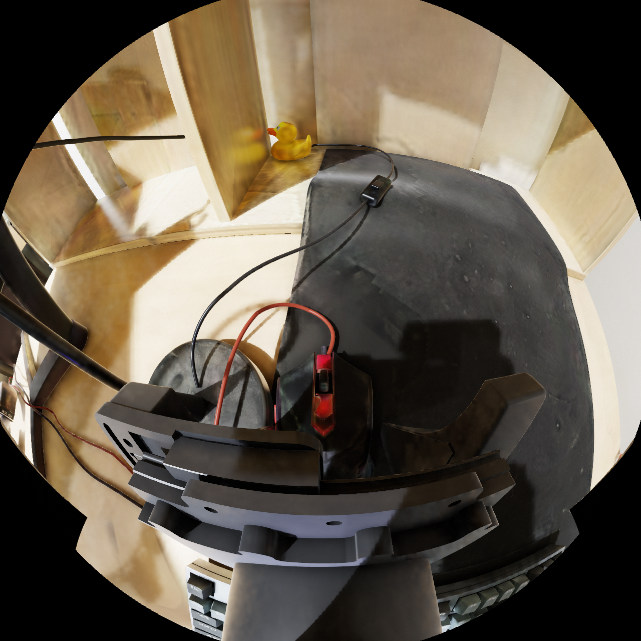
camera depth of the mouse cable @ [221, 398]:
13.6 centimeters
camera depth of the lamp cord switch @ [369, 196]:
21.6 centimeters
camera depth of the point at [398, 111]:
25.8 centimeters
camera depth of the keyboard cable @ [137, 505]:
11.9 centimeters
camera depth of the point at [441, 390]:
16.8 centimeters
